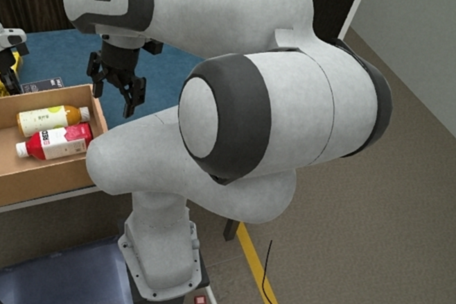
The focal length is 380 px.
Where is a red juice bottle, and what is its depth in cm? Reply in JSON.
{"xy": [65, 146], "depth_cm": 100.2}
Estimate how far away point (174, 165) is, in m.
0.481
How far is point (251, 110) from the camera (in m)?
0.285
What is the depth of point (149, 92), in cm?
124.0
